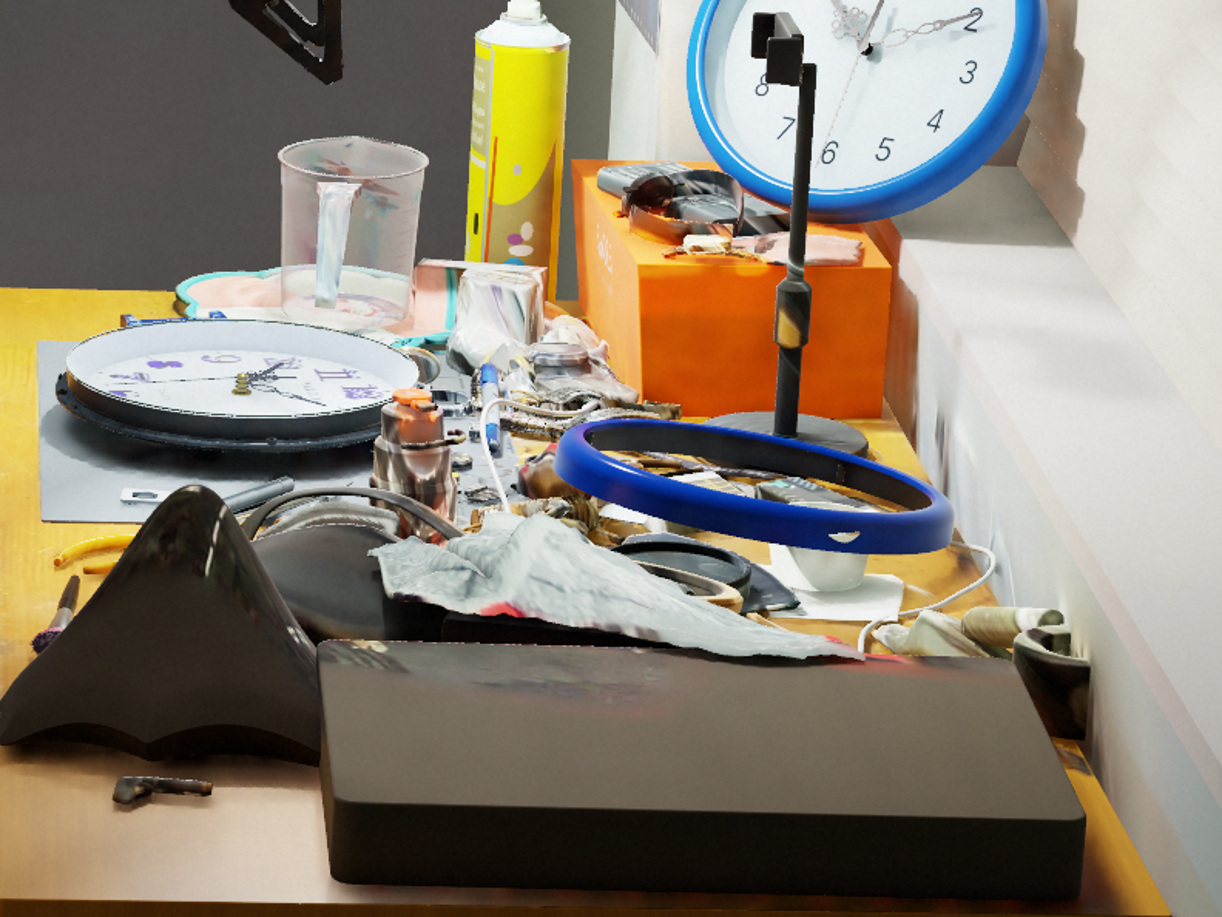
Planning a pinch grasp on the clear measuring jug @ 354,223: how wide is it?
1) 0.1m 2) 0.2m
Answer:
1)
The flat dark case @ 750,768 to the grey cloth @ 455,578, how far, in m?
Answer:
0.3m
